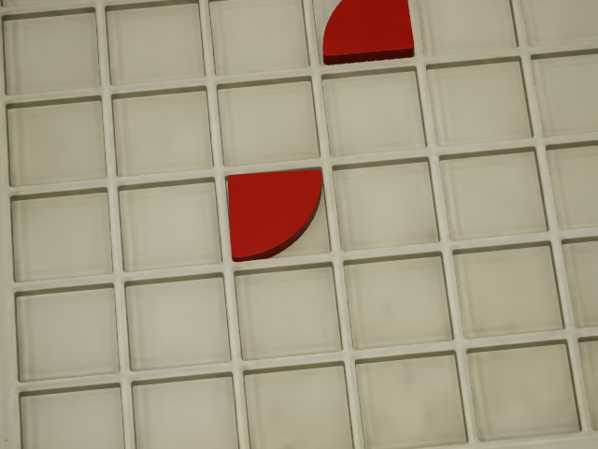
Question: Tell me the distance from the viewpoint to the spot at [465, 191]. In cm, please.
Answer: Roughly 65.8 cm

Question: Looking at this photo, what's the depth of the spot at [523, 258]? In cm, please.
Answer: Roughly 64.8 cm

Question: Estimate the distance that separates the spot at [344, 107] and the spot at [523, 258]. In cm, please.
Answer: Roughly 6.8 cm

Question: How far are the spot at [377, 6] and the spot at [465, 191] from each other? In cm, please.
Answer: Roughly 6.2 cm

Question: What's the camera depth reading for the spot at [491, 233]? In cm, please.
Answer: Roughly 65.2 cm

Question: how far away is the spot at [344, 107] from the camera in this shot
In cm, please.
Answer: Roughly 67.1 cm

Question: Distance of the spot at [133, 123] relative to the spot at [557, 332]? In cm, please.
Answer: Roughly 13.2 cm

